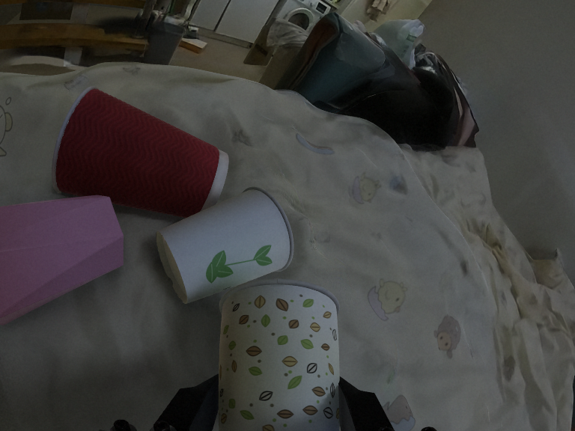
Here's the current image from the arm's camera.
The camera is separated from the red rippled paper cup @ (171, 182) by 7 in.
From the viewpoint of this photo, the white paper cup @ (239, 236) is 7 in away.
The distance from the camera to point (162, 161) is 7 in.
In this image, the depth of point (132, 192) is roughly 7 in.
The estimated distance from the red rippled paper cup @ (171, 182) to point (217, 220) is 2 in.
